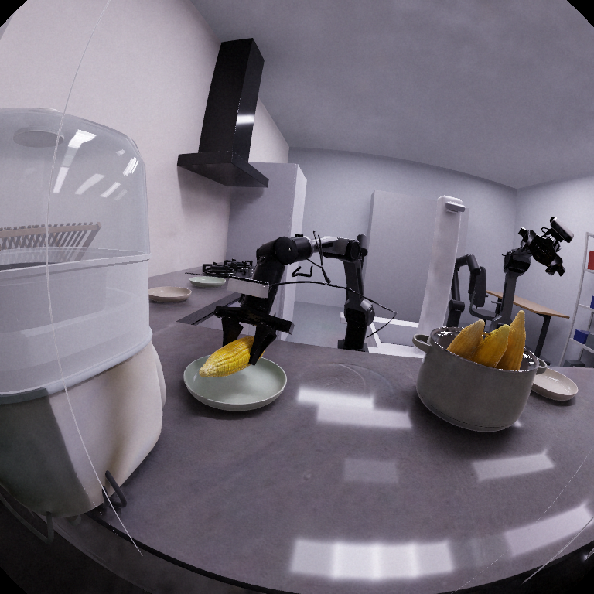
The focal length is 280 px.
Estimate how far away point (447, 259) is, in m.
0.908
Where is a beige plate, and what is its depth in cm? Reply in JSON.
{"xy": [167, 294], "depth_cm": 112.8}
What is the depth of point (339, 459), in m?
0.344
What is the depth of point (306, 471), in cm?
31.7
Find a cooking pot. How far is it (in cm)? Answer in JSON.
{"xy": [461, 397], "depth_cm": 38.6}
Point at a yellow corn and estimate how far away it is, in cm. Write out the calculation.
Location: (236, 360)
Edges: (222, 347), (235, 372)
Size in pixels = √((235 - 222)² + (372 - 347)²) = 28 px
True size ≈ 4.7 cm
Distance from the camera = focal length × true size / size in pixels = 280 × 4.7 / 28 = 47.0 cm
